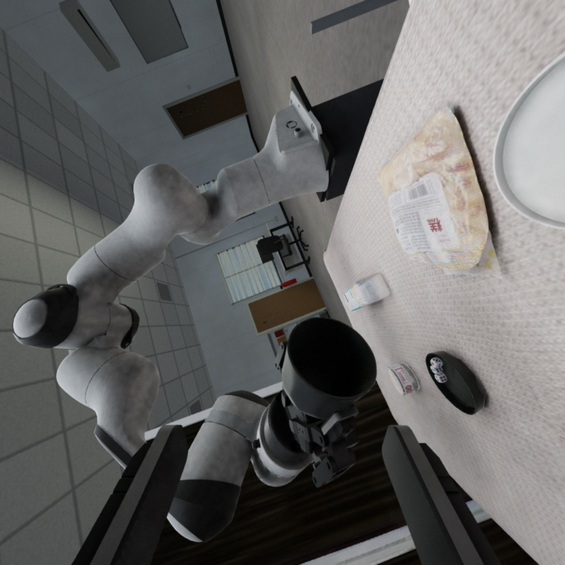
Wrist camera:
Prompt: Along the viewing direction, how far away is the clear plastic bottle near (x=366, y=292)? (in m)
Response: 0.402 m

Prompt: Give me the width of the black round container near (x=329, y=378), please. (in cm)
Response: 8.5 cm

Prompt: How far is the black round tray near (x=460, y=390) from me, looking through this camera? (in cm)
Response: 29.5 cm

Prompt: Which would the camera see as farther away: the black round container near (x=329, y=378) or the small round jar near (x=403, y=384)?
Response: The small round jar

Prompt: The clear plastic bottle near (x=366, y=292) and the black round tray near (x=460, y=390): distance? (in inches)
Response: 7.5 in

